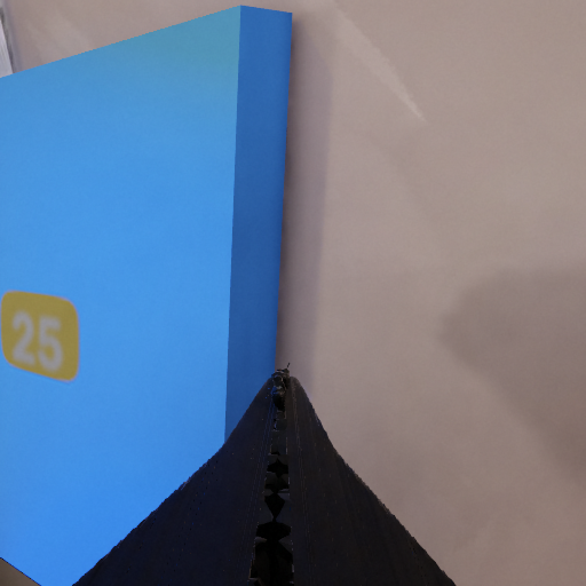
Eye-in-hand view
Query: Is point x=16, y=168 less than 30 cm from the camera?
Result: yes
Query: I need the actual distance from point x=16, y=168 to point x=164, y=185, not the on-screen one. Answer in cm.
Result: 8.5 cm
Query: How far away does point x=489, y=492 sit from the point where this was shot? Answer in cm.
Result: 12.8 cm
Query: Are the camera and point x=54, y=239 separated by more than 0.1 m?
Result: yes
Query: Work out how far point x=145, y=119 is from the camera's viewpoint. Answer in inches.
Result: 5.7 in
